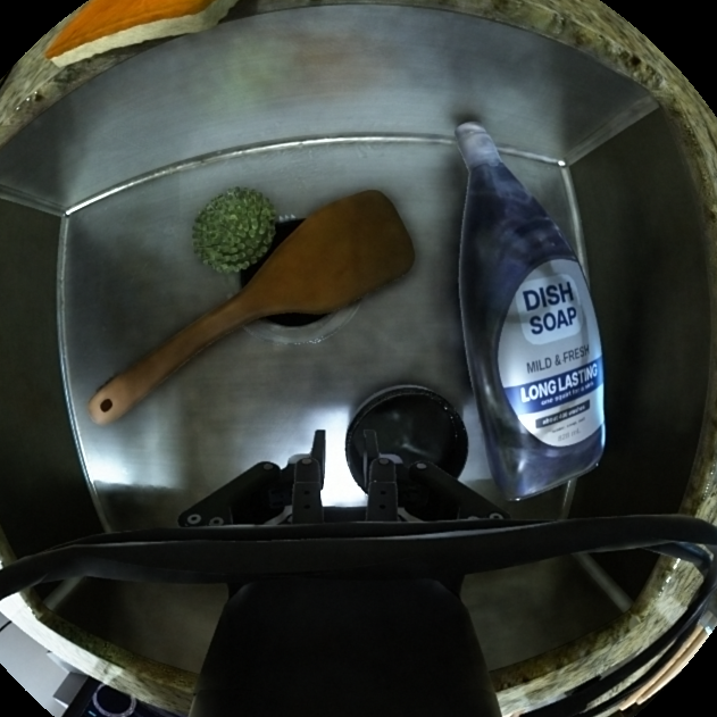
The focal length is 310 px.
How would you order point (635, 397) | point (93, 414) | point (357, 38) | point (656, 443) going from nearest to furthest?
point (357, 38)
point (656, 443)
point (635, 397)
point (93, 414)

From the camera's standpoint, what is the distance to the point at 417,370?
240 mm

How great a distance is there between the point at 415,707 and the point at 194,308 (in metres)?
0.27

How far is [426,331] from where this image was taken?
0.24m

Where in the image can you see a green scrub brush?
(249, 223)

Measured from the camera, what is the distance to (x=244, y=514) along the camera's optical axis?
0.391ft

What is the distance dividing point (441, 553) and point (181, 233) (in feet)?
0.93

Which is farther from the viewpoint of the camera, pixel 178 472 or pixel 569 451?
pixel 178 472

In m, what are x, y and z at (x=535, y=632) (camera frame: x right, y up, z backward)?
(0.139, -0.204, -0.142)

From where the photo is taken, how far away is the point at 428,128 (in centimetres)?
20.2

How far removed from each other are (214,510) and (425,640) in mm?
94

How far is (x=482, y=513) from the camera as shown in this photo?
105 mm

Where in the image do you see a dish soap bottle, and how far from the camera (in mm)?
(531, 438), 187 mm

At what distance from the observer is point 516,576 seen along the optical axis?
0.21 meters

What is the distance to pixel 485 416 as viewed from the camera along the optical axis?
20.5 cm

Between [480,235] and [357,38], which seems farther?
[480,235]

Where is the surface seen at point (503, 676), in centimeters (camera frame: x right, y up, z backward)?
(10.3, -21.2, -11.3)

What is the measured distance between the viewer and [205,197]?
0.716ft

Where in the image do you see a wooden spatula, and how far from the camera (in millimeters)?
(347, 250), 221 millimeters

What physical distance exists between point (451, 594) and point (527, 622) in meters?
0.21
